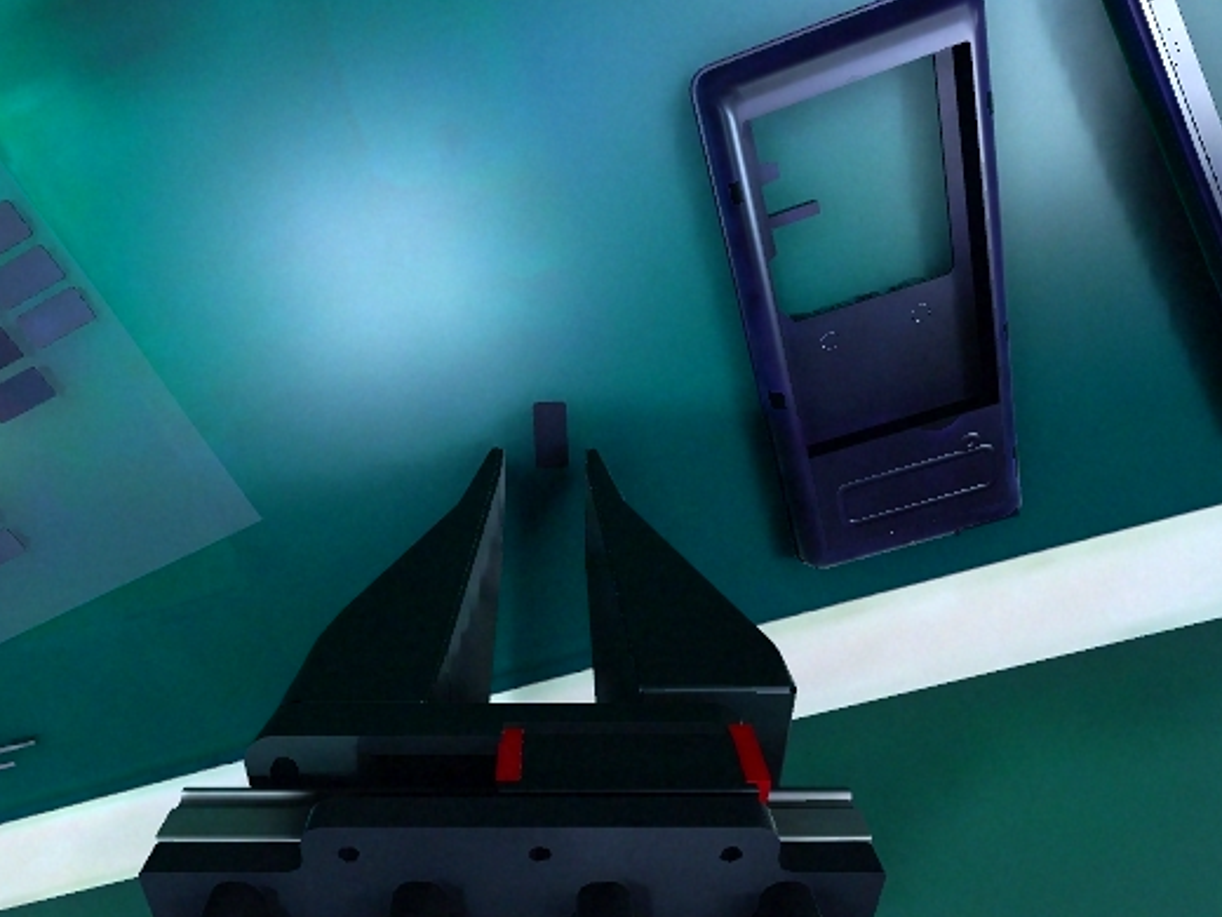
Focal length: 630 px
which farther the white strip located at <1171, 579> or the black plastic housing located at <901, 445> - The white strip
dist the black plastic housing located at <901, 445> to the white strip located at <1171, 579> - 10.2 cm
